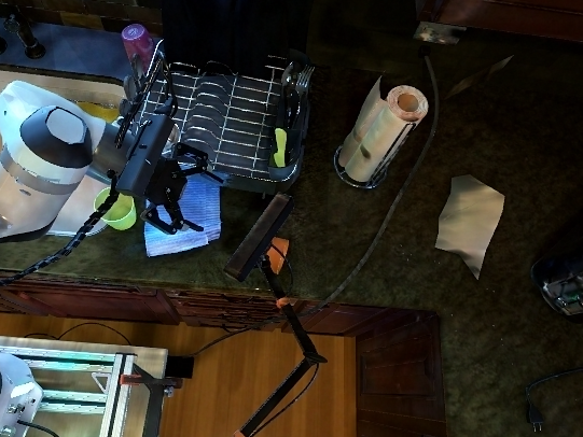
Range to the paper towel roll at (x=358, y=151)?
Around 39.2 inches.
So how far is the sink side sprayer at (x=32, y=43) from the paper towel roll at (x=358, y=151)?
31.9 inches
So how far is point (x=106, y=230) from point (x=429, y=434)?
It comes to 35.3 inches.
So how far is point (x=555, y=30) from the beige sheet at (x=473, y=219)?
~21.8 inches
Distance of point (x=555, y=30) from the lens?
About 23.1 inches from the camera.
